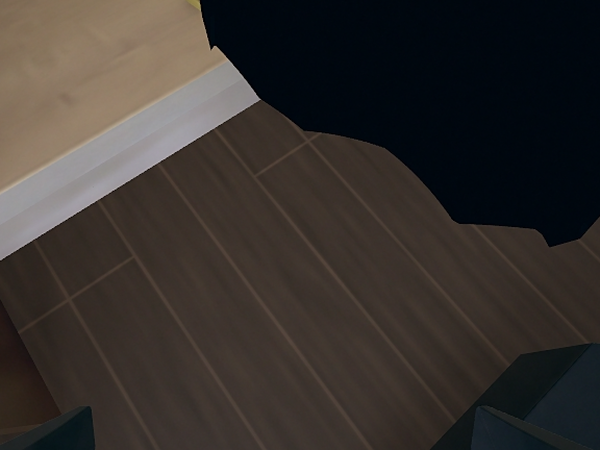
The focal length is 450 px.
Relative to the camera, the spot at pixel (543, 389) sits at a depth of 72.4 cm.
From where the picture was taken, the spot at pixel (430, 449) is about 85.0 cm away.
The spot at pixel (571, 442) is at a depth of 9.3 cm.
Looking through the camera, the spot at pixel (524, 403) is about 72.9 cm away.
